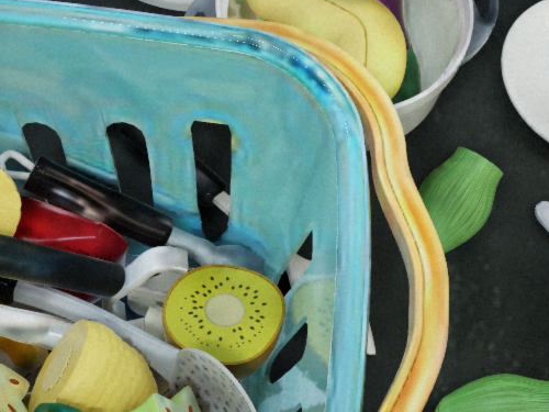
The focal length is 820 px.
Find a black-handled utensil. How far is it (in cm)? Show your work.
Pixel: (137, 219)
Endpoints: (121, 235), (138, 200)
Span in the image = √((138 - 121)² + (235 - 200)²) = 39 px
Real span ≈ 1.6 cm
Distance from the camera = focal length · real span / span in the image = 820 · 1.6 / 39 = 33.6 cm
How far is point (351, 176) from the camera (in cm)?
25.1
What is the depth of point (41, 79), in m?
0.283
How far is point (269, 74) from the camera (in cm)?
27.2
